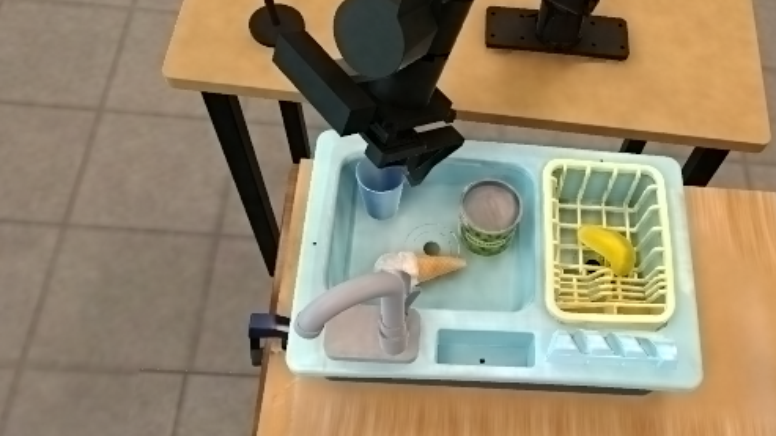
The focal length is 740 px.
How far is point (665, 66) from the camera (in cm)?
102.5
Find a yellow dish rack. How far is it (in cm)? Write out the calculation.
Pixel: (606, 318)
Edges: (543, 245), (670, 245)
Size in the image = 670 − 543 = 127 px
True size ≈ 13.3 cm
Depth = focal length × true size ÷ size in the image = 740 × 13.3 ÷ 127 = 77.5 cm
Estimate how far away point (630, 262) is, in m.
0.777
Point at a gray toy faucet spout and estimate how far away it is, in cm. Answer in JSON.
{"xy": [350, 291], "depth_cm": 52.9}
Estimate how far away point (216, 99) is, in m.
1.025
